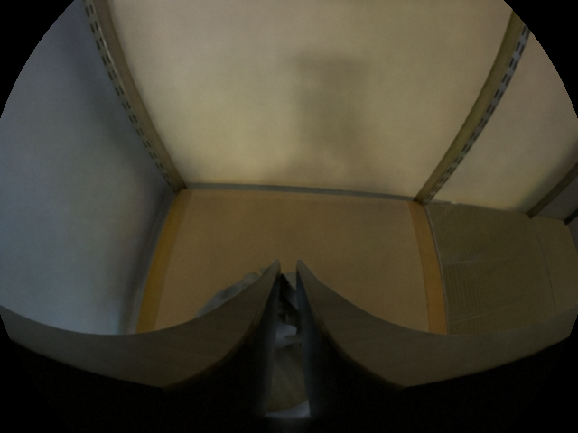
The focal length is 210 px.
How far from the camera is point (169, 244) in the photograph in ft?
1.27

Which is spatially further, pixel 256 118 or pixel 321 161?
pixel 321 161

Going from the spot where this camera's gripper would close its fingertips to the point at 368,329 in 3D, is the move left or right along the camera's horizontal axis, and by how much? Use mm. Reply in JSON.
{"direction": "right", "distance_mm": 16}

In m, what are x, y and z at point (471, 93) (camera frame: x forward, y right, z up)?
(0.211, 0.304, 0.205)

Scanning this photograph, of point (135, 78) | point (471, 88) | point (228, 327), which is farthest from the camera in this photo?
point (135, 78)

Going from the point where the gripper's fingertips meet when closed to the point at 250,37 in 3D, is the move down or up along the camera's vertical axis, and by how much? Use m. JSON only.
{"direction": "up", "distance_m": 0.267}

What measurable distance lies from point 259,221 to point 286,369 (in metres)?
0.32

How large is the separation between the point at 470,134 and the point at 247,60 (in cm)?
38.6

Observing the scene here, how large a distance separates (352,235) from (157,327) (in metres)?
0.41

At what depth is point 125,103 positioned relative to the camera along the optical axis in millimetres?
244

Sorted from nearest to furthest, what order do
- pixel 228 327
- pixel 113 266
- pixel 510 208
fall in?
pixel 228 327
pixel 113 266
pixel 510 208

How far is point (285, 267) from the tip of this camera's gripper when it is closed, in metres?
0.26

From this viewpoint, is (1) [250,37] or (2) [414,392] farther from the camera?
(1) [250,37]

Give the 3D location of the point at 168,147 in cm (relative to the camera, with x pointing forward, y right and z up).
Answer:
(39.0, -26.3, 15.1)

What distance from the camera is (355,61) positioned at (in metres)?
0.23

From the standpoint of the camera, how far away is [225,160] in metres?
0.42

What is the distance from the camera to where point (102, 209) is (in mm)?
269

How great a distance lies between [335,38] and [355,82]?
75 millimetres

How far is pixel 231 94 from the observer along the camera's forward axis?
289mm

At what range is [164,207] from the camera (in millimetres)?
479

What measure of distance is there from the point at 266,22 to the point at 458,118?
1.140ft

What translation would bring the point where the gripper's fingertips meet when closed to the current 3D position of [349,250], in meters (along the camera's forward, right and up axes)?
(0.268, 0.116, -0.038)

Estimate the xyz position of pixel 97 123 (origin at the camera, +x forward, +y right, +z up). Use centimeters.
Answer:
(22.6, -32.4, 15.9)

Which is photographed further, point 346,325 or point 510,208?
point 510,208

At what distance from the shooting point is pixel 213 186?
50.3cm

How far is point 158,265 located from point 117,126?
287 mm

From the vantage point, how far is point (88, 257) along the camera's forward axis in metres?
0.23
